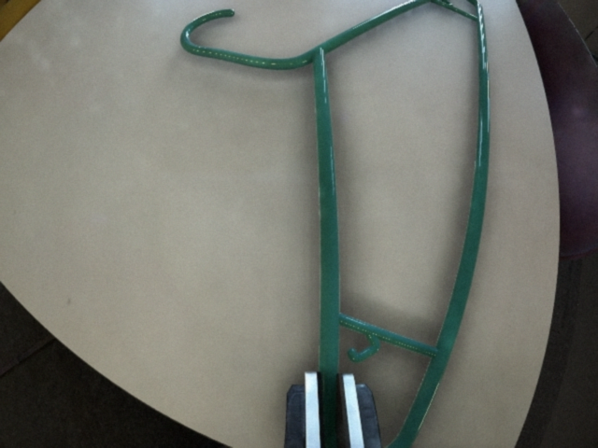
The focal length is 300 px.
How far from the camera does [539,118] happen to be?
17.5cm

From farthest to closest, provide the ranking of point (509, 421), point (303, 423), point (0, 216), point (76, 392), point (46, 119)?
point (76, 392)
point (46, 119)
point (0, 216)
point (509, 421)
point (303, 423)

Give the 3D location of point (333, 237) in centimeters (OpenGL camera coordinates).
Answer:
(1.4, -0.6, -12.5)

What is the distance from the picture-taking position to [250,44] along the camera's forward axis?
18.8cm

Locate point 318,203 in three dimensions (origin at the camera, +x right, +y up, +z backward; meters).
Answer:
(0.010, 0.010, -0.149)

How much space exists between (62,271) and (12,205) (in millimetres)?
86

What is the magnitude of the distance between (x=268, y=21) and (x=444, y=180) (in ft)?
0.591

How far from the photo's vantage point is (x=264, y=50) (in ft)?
0.607

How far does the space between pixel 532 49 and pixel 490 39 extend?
0.067m

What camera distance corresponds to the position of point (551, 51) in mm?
281

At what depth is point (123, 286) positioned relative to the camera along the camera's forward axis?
13.4 cm

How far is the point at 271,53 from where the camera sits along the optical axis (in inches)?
7.24

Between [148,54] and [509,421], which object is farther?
[148,54]

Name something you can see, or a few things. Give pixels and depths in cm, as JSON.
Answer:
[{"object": "green coat hanger", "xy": [326, 326], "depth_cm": 11.3}]

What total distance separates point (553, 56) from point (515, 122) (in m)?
0.309

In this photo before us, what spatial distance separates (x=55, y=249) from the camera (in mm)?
139

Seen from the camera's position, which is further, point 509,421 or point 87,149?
point 87,149

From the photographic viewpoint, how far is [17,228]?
0.467ft
